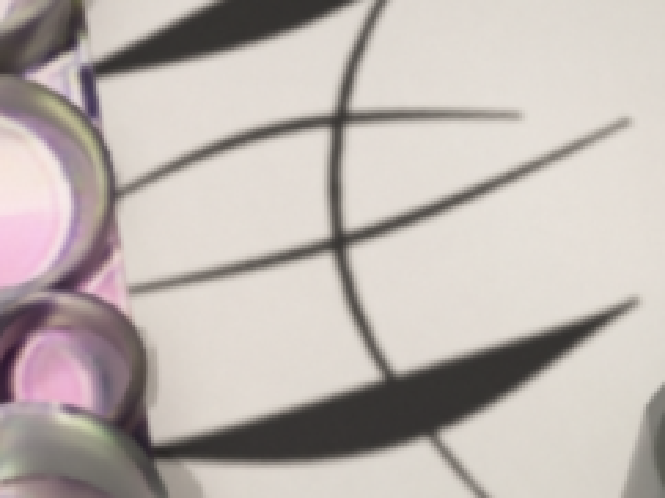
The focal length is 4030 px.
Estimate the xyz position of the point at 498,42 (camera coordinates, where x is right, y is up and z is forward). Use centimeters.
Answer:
(2.2, 2.8, 53.9)

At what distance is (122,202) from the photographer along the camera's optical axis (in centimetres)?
52.6

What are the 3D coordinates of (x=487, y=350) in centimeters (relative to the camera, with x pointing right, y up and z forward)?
(2.0, -1.3, 51.9)

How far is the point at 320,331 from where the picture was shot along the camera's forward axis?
519 mm

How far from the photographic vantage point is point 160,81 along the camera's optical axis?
0.534 meters

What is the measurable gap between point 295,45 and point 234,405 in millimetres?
53

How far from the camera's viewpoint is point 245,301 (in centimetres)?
52.0

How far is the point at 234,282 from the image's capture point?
1.711 ft

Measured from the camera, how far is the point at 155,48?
1.759ft

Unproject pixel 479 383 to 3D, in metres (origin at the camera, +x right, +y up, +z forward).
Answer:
(0.019, -0.017, 0.517)

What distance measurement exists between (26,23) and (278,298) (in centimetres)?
4.9

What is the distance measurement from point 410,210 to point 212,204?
0.026 m

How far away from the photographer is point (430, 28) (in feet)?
1.770

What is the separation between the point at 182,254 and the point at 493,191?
4.2 cm

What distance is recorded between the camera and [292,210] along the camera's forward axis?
527 mm

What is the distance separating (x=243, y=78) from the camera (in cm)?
53.5

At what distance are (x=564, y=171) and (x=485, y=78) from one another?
0.017 metres
